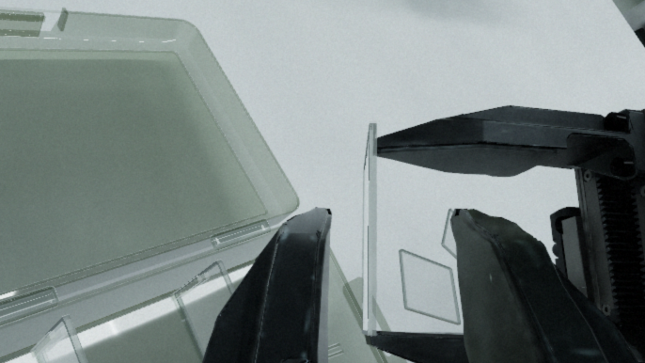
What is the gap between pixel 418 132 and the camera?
0.14 m

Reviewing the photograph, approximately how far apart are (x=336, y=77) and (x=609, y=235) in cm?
24.5

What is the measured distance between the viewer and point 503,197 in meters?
0.45

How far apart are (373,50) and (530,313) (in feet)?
1.25

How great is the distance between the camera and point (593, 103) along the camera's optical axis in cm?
79.7

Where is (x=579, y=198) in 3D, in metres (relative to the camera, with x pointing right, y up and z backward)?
(0.087, -0.006, -0.166)

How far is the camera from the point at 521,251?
0.241 feet

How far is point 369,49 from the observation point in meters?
0.42

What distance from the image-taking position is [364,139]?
1.156 ft

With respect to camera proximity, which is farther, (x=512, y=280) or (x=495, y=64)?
(x=495, y=64)

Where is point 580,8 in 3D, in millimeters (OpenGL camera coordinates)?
(578, 386, -1106)

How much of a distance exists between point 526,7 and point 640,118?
2.485 ft

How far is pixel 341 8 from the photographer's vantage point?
0.42 m

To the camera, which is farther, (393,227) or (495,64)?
(495,64)

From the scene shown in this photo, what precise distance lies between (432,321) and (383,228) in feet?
0.21

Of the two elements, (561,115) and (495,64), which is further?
(495,64)

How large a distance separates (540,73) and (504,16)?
9.9 centimetres

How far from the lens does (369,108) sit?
376 millimetres

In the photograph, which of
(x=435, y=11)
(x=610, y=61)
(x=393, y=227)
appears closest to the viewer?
(x=393, y=227)

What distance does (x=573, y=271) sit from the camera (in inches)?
6.41

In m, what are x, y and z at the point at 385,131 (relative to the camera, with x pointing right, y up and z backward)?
(0.048, 0.038, -0.374)

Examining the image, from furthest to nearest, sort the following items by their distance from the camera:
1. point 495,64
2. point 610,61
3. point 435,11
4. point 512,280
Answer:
point 610,61 → point 495,64 → point 435,11 → point 512,280

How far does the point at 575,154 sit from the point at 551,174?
42.8 cm
